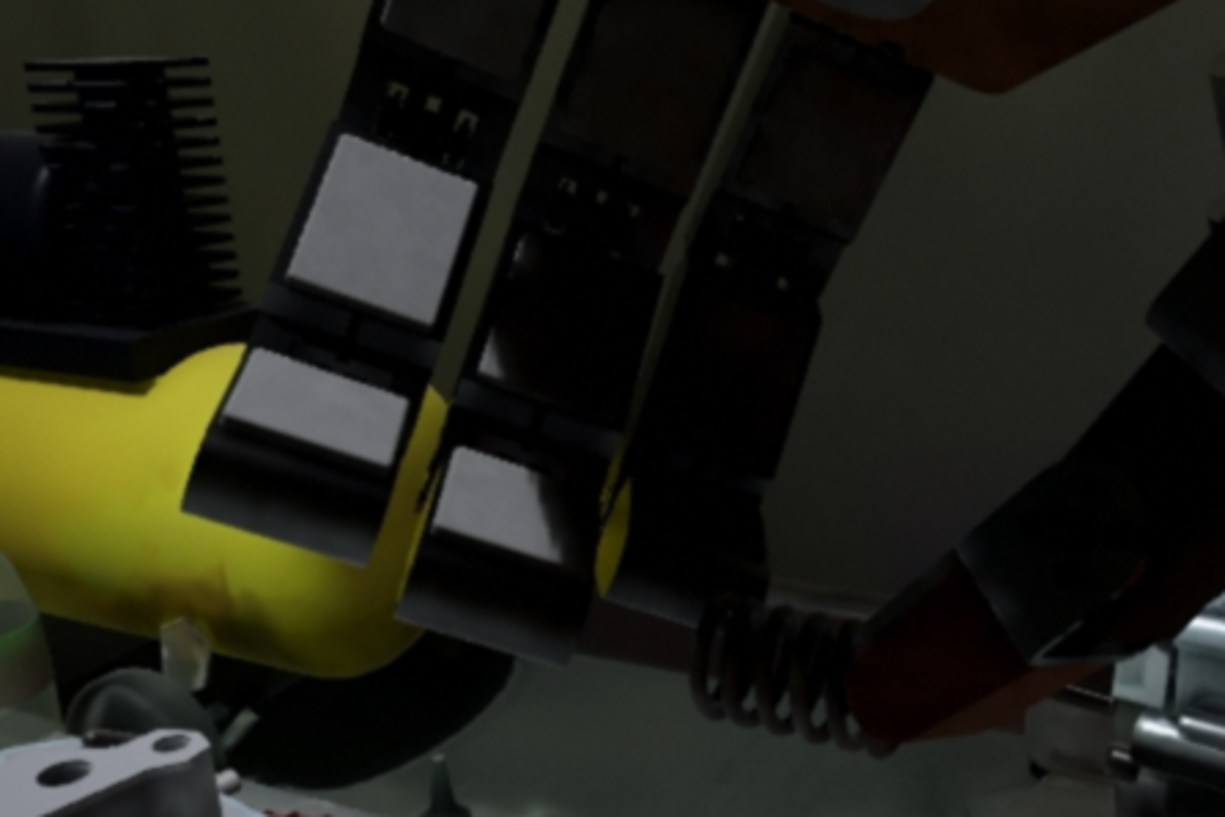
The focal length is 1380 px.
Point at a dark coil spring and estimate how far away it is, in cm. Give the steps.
Location: (749, 662)
Opposite edges: (788, 736), (812, 614)
Apparent size = sqrt((812 - 788)**2 + (736 - 614)**2) = 124 px
Actual size ~ 2.3 cm
Depth = focal length * actual size / apparent size = 1380 * 2.3 / 124 = 25.6 cm
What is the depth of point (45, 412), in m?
0.997
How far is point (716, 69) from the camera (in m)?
0.261
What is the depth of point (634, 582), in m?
0.253
